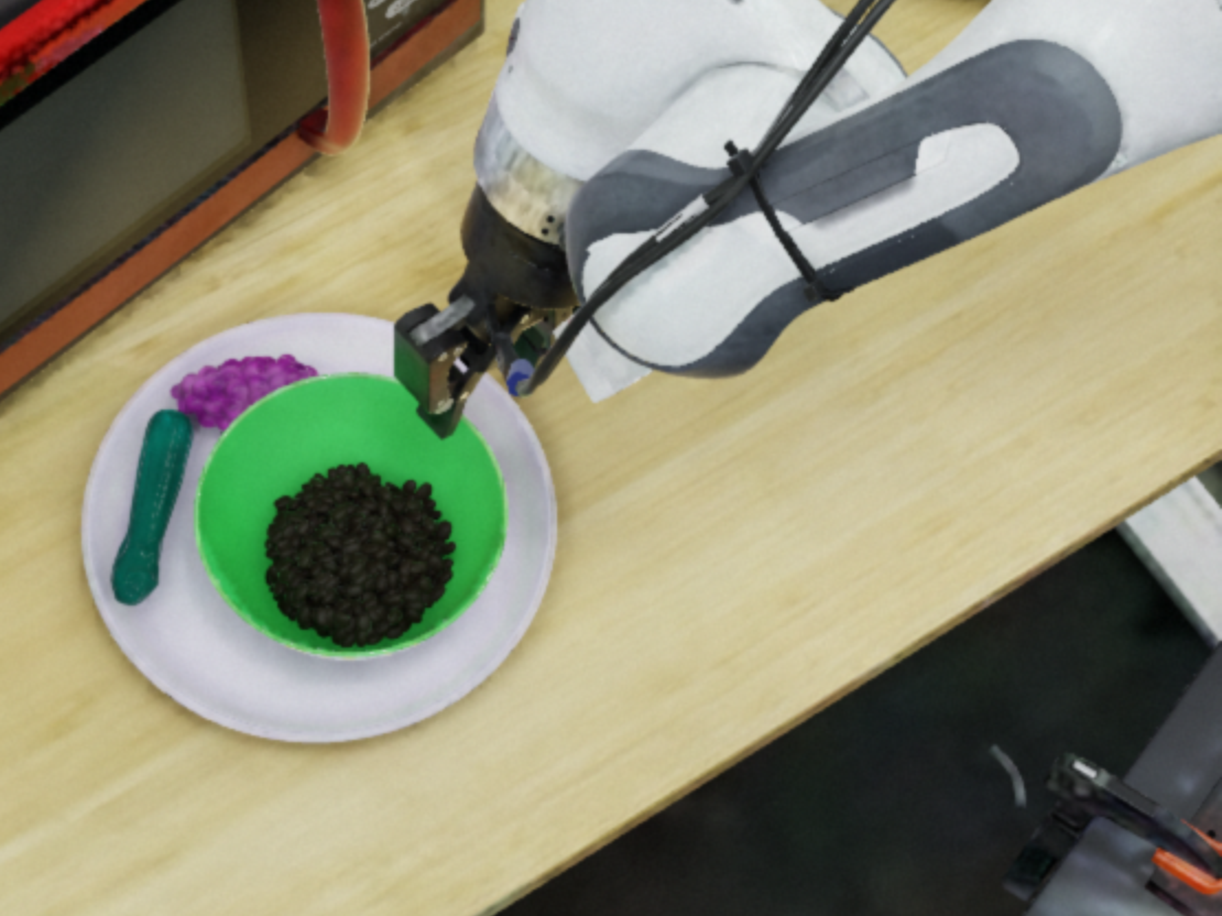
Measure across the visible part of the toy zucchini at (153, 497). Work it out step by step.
Physical span ≈ 11.0 cm
Edges: (127, 605), (175, 410)
Span in pixels = √((175 − 127)² + (605 − 410)²) = 201 px
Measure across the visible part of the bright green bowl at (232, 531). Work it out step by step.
Physical span ≈ 15.6 cm
Edges: (213, 445), (483, 588)
Span in pixels = √((483 − 213)² + (588 − 445)²) = 306 px
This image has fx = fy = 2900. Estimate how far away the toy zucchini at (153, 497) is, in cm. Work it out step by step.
Distance from the camera = focal length × physical span ÷ span in pixels = 2900 × 11.0 ÷ 201 = 158.7 cm
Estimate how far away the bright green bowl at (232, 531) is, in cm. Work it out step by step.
Distance from the camera = focal length × physical span ÷ span in pixels = 2900 × 15.6 ÷ 306 = 147.8 cm
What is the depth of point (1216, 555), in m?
2.42
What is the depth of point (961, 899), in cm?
229.9
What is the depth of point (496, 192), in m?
1.30
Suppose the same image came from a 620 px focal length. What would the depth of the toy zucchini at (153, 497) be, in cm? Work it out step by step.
Distance from the camera = focal length × physical span ÷ span in pixels = 620 × 11.0 ÷ 201 = 33.9 cm
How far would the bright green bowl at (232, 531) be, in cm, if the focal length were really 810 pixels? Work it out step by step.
Distance from the camera = focal length × physical span ÷ span in pixels = 810 × 15.6 ÷ 306 = 41.3 cm
